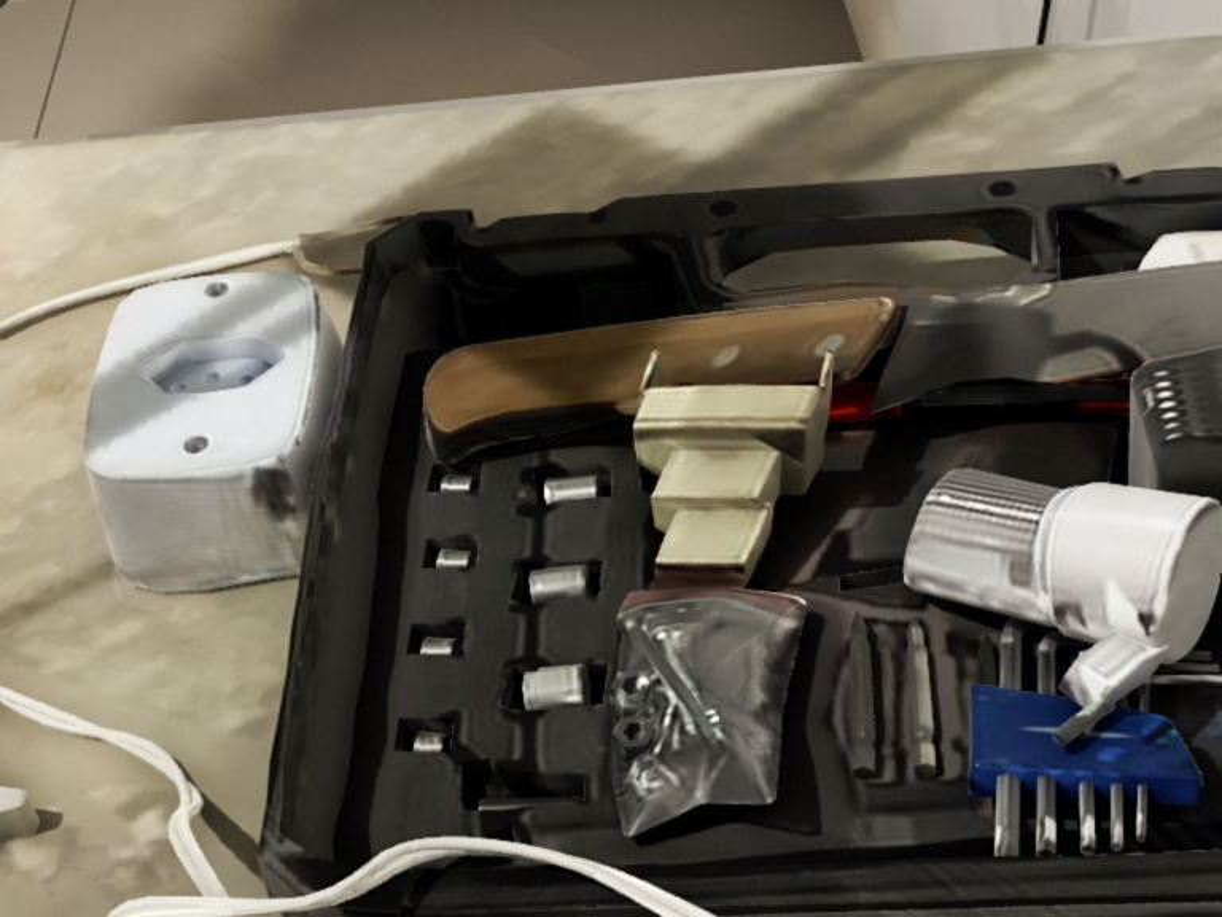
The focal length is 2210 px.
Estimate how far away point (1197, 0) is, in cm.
115.7
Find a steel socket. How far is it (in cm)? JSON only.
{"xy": [549, 588], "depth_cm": 59.4}
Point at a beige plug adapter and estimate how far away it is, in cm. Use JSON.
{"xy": [743, 446], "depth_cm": 58.4}
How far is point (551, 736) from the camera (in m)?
0.558
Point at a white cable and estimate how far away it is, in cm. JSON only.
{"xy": [185, 905], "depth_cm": 47.4}
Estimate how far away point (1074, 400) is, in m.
0.619
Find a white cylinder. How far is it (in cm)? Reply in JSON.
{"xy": [1084, 581], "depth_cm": 52.9}
